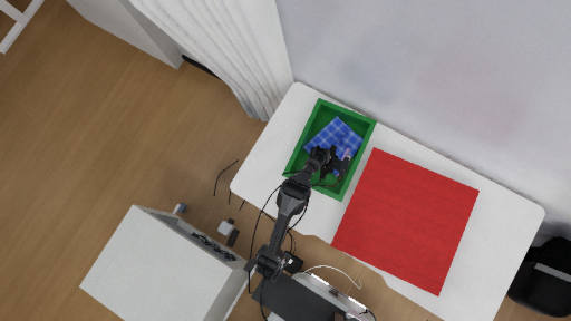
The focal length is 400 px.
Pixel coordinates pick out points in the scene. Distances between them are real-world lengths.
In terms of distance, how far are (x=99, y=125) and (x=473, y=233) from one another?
7.886 feet

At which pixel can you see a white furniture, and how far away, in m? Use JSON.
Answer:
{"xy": [149, 242], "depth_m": 1.914}

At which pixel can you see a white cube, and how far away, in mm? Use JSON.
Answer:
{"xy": [223, 229], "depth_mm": 2429}

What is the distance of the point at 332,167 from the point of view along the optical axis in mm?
1586

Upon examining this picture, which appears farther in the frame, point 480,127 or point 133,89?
point 133,89

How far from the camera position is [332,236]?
1707 millimetres

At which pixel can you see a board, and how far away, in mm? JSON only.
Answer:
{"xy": [398, 200], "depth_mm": 1635}

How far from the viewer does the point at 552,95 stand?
3.285ft

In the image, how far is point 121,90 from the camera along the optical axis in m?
2.816

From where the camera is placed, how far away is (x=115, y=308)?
1.864m

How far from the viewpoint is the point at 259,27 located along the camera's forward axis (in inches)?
54.27

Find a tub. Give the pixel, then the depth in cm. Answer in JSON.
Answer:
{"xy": [364, 129], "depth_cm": 179.0}

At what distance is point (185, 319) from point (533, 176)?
61.08 inches

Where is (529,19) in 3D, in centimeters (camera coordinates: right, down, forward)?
(50.1, -29.0, 82.5)

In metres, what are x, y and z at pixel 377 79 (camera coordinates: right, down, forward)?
(0.333, -0.293, 1.455)

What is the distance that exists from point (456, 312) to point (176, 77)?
2.209 meters

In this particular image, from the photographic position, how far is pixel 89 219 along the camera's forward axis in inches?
103.69

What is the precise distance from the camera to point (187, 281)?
185.4 centimetres

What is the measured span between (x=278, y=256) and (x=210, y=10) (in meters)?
0.839

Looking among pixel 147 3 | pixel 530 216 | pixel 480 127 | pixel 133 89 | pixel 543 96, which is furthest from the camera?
pixel 133 89

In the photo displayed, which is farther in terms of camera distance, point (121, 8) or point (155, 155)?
point (155, 155)
